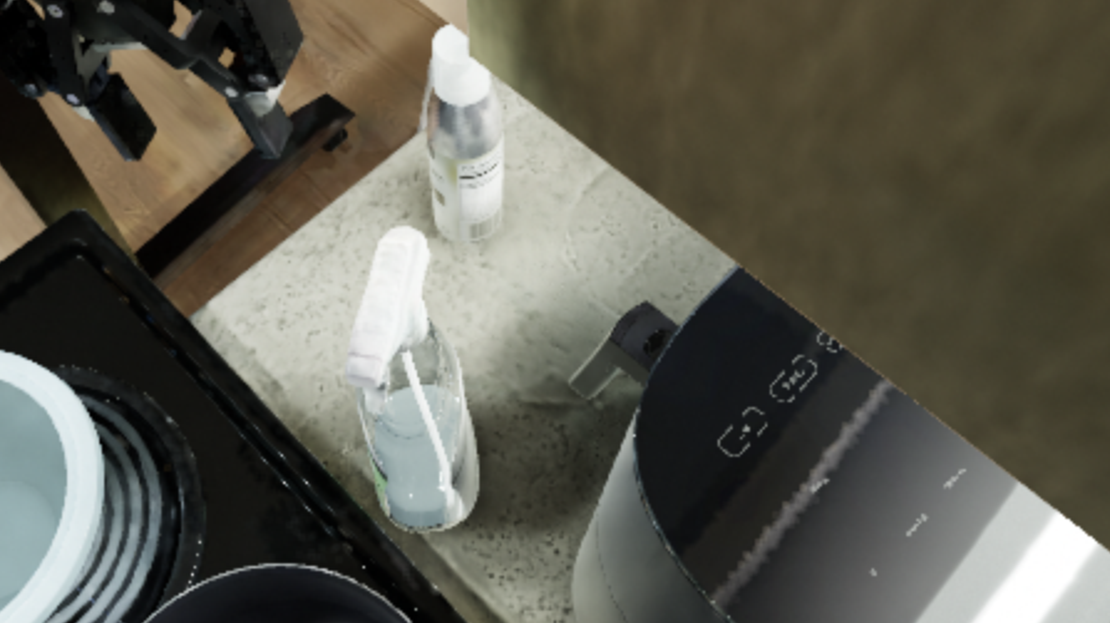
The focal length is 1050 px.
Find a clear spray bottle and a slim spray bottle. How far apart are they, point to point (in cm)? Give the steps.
Clear spray bottle: pixel (433, 440), depth ≈ 57.2 cm
Slim spray bottle: pixel (468, 167), depth ≈ 70.7 cm
Gap in the image plane ≈ 15.8 cm
Depth gap = 70.7 − 57.2 = 13.5 cm
Distance = √(gap in the image plane² + depth gap²) = √(15.8² + 13.5²) = 20.8 cm
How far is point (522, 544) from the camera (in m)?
0.688
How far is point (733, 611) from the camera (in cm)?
38.6
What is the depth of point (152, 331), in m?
0.729
